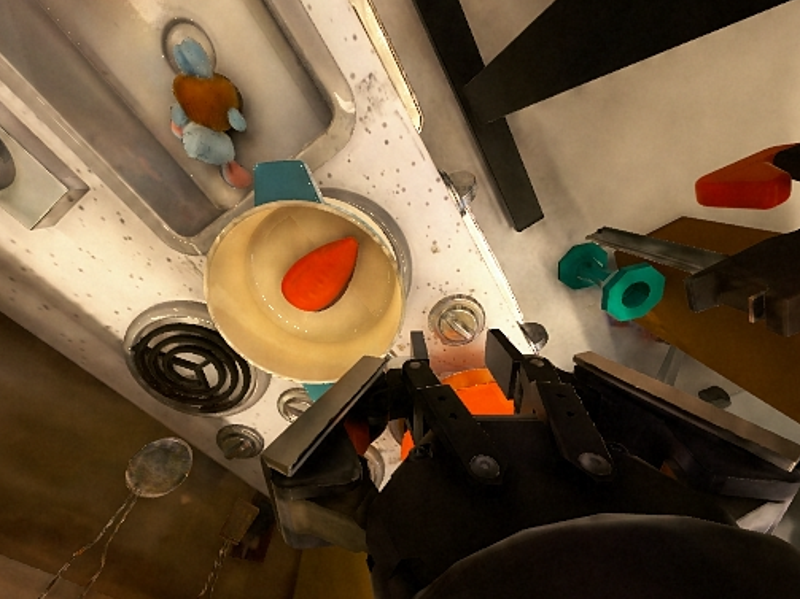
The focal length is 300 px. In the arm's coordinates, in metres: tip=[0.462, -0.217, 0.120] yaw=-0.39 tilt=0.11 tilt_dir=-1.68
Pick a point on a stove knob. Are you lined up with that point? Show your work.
Stove knob: at (455, 324)
Where the gripper would land: (427, 279)
Gap right in the picture ≈ 0.023 m
Gap up in the picture ≈ -0.036 m
Picture right, in the arm's axes = (cos(yaw), sin(yaw)) = (cos(-0.39), sin(-0.39)) = (0.925, -0.380)
Picture up, in the arm's axes = (-sin(yaw), cos(yaw)) = (0.380, 0.925)
Move = gap right · picture right + gap up · picture up = 0.023 · (0.925, -0.380) + (-0.036) · (0.380, 0.925) = (0.008, -0.042) m
Goal = tip + move = (0.462, -0.217) + (0.008, -0.042) = (0.470, -0.259) m
Length of the move = √(0.008² + (-0.042)²) = 0.043 m
Lined up (within 0.02 m)? 0.043 ≥ 0.02, so no
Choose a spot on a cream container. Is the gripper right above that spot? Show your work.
Cream container: at (376, 293)
Where the gripper would land: (427, 279)
Gap right in the picture ≈ -0.045 m
Gap up in the picture ≈ -0.002 m
Picture right, in the arm's axes = (cos(yaw), sin(yaw)) = (cos(-0.39), sin(-0.39)) = (0.925, -0.380)
Picture up, in the arm's axes = (-sin(yaw), cos(yaw)) = (0.380, 0.925)
Move = gap right · picture right + gap up · picture up = -0.045 · (0.925, -0.380) + (-0.002) · (0.380, 0.925) = (-0.042, 0.015) m
Goal = tip + move = (0.462, -0.217) + (-0.042, 0.015) = (0.420, -0.202) m
Length of the move = √((-0.042)² + 0.015²) = 0.045 m
Lined up (within 0.02 m)? 0.045 ≥ 0.02, so no
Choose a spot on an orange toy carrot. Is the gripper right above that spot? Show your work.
Orange toy carrot: at (334, 261)
Where the gripper would land: (427, 279)
Gap right in the picture ≈ -0.074 m
Gap up in the picture ≈ 0.030 m
Picture right, in the arm's axes = (cos(yaw), sin(yaw)) = (cos(-0.39), sin(-0.39)) = (0.925, -0.380)
Picture up, in the arm's axes = (-sin(yaw), cos(yaw)) = (0.380, 0.925)
Move = gap right · picture right + gap up · picture up = -0.074 · (0.925, -0.380) + 0.030 · (0.380, 0.925) = (-0.057, 0.056) m
Goal = tip + move = (0.462, -0.217) + (-0.057, 0.056) = (0.405, -0.161) m
Length of the move = √((-0.057)² + 0.056²) = 0.080 m
Lined up (within 0.02 m)? 0.080 ≥ 0.02, so no
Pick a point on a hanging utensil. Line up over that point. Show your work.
Hanging utensil: at (156, 467)
Where the gripper would land: (427, 279)
Gap right in the picture ≈ -0.239 m
Gap up in the picture ≈ -0.133 m
Picture right, in the arm's axes = (cos(yaw), sin(yaw)) = (cos(-0.39), sin(-0.39)) = (0.925, -0.380)
Picture up, in the arm's axes = (-sin(yaw), cos(yaw)) = (0.380, 0.925)
Move = gap right · picture right + gap up · picture up = -0.239 · (0.925, -0.380) + (-0.133) · (0.380, 0.925) = (-0.272, -0.032) m
Goal = tip + move = (0.462, -0.217) + (-0.272, -0.032) = (0.190, -0.249) m
Length of the move = √((-0.272)² + (-0.032)²) = 0.274 m
Lined up before moving (within 0.02 m)? 0.274 ≥ 0.02, so no
